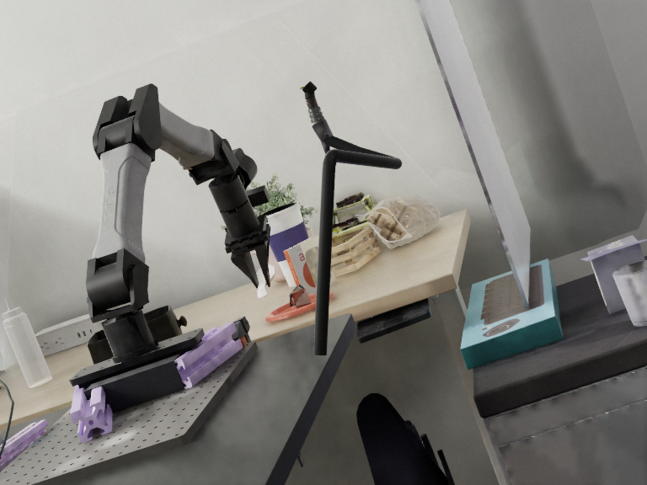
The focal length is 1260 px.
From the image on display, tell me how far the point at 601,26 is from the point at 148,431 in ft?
5.24

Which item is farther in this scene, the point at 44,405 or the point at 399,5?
the point at 399,5

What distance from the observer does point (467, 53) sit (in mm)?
2730

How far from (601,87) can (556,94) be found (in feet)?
0.33

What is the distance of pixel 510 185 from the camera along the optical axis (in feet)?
8.66

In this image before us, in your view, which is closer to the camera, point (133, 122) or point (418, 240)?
point (133, 122)

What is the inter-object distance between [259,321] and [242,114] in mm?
711

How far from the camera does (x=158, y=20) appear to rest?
9.473 ft

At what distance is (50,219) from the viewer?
3006 millimetres

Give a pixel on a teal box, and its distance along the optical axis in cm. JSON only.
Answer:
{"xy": [489, 327], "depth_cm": 207.5}

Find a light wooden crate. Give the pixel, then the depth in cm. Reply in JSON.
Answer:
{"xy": [347, 262], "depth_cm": 252.1}

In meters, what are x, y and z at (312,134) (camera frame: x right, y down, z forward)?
(-0.024, -0.249, 2.884)

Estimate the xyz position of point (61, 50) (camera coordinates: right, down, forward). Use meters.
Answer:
(-0.612, -0.447, 2.931)

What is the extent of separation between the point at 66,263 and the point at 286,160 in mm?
597

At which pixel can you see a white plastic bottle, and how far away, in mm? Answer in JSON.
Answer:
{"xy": [34, 365], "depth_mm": 2553}

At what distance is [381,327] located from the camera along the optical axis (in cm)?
212.9

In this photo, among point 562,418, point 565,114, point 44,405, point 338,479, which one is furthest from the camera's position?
point 338,479

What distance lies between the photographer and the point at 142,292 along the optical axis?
71.77 inches

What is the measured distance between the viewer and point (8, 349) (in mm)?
3079

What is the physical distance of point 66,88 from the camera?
2945 millimetres
